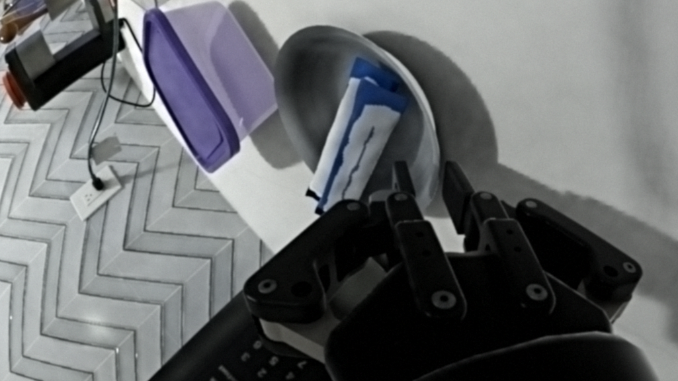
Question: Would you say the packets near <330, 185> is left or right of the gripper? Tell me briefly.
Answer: Left, I think.

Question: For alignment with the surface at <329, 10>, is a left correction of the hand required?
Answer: yes

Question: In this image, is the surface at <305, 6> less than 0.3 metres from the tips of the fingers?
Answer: yes

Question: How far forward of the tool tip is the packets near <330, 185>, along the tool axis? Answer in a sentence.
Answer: The packets near <330, 185> are 0.044 metres ahead.

